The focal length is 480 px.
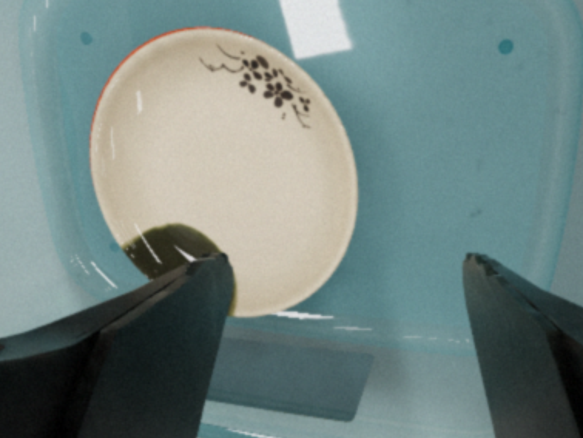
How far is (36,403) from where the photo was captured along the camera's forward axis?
0.077 meters

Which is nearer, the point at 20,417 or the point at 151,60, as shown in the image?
the point at 20,417

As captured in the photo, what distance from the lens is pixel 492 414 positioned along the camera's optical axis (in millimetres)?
114

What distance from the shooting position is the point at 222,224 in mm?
277

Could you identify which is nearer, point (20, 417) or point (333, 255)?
point (20, 417)

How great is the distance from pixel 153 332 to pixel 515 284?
0.078 m

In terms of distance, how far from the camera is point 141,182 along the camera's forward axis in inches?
11.35

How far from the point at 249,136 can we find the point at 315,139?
3.6 centimetres

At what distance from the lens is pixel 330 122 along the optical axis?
0.228 m

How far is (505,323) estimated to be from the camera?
0.328 ft

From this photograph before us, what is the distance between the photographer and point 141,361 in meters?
0.100

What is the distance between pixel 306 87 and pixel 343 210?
0.202 feet

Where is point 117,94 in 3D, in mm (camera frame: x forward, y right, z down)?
(267, -87, -64)

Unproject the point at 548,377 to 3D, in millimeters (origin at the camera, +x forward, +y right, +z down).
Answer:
(77, 44, 27)

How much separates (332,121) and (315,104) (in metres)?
0.012

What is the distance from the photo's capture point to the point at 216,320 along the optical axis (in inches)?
5.48
